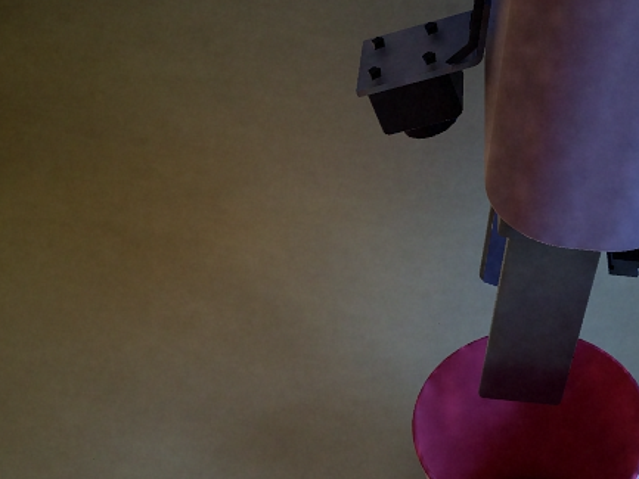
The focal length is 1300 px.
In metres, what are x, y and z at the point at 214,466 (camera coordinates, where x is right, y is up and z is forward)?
(-0.041, -0.090, 0.512)

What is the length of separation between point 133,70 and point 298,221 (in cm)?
15.1

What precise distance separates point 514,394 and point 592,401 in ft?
0.16

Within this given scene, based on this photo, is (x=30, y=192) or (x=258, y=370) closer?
(x=258, y=370)

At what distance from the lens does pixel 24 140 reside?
66.0 centimetres

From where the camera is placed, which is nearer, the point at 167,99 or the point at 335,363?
the point at 335,363

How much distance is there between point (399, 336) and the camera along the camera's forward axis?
1.786ft

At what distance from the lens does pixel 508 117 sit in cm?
30.0

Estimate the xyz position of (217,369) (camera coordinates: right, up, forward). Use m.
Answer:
(-0.043, -0.055, 0.545)

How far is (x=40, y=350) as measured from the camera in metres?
0.56

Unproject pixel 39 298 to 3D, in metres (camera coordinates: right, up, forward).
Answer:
(-0.126, -0.027, 0.585)

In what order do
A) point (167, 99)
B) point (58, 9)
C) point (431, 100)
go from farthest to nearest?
point (58, 9), point (167, 99), point (431, 100)

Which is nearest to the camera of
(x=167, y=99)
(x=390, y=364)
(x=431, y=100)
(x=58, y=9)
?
(x=431, y=100)

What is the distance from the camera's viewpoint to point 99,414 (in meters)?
0.54

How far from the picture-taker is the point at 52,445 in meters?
0.53

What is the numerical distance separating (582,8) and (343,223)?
33.1 centimetres

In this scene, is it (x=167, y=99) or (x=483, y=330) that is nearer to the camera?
(x=483, y=330)

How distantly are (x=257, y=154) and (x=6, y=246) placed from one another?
12.7cm

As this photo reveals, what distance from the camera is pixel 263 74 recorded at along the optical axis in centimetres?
67.3

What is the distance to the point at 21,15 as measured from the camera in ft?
2.41

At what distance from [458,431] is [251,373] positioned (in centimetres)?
11.8

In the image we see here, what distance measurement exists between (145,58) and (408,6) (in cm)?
14.3

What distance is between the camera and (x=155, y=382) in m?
0.54
